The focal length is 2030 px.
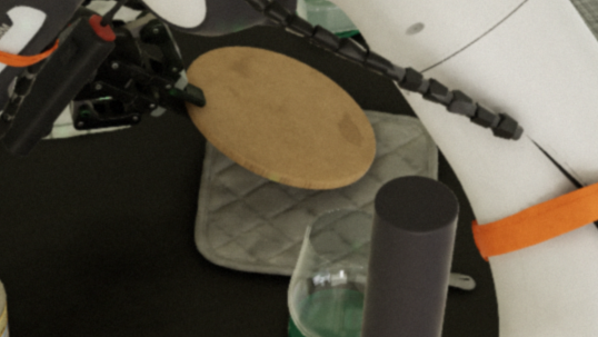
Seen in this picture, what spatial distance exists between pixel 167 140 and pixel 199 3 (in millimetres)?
692

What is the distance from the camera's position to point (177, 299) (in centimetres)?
170.6

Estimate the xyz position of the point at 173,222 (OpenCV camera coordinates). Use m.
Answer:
(-0.110, 0.048, 1.774)

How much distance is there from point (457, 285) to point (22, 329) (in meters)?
0.369

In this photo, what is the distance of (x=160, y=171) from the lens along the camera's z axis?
182.2 cm

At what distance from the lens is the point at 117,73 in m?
1.715

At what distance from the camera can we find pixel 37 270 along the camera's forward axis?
1723 millimetres

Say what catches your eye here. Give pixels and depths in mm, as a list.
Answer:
- round wooden board (251, 89): 1815 mm

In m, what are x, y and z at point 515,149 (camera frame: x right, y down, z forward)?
(0.122, -0.011, 1.149)

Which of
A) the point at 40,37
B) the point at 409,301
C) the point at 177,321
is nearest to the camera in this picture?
the point at 409,301

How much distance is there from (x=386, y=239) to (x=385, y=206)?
11 millimetres

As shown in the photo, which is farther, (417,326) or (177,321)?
(177,321)

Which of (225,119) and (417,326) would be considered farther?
(225,119)

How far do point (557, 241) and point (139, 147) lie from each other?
759 millimetres

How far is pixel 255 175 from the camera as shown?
5.921 feet

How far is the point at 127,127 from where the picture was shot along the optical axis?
1.864 metres

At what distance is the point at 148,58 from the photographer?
1735mm

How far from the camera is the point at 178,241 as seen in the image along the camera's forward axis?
1.757 m
